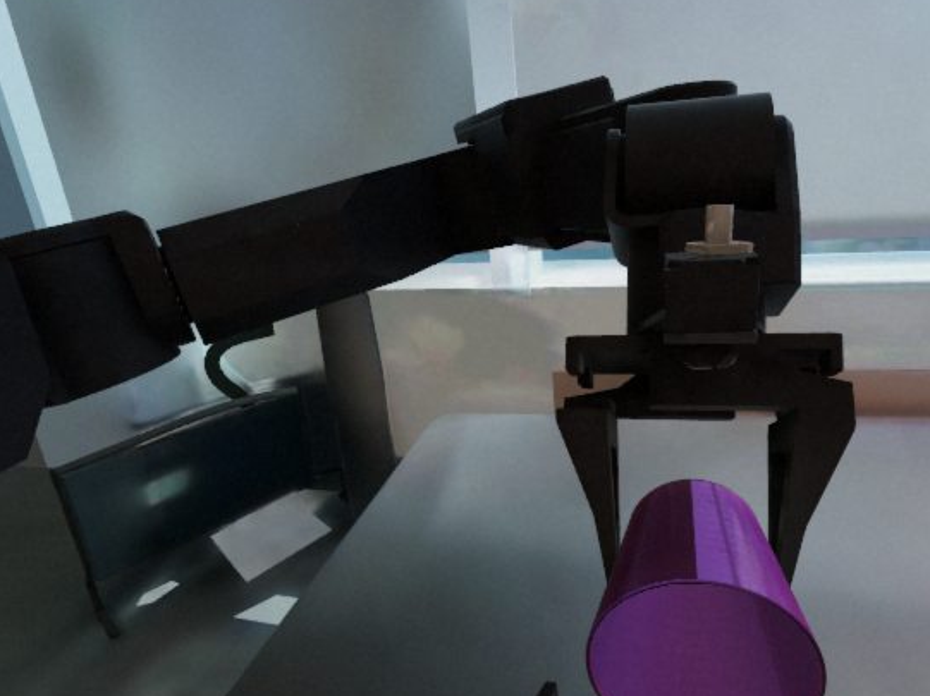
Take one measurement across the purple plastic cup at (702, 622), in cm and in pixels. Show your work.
Actual span ≈ 7.4 cm
Endpoints: (589, 677), (786, 582)
Span in the image = √((786 − 589)² + (677 − 582)²) = 219 px
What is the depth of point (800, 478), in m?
0.24
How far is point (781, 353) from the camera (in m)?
0.25
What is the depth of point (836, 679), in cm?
47.2
